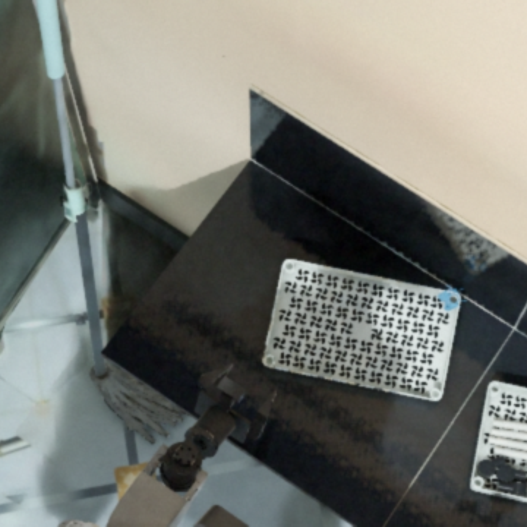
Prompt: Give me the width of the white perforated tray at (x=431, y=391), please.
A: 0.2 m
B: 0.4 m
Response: A

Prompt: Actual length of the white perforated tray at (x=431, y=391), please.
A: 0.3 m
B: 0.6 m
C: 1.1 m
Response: A

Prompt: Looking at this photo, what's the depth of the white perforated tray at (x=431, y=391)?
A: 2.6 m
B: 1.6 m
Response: A

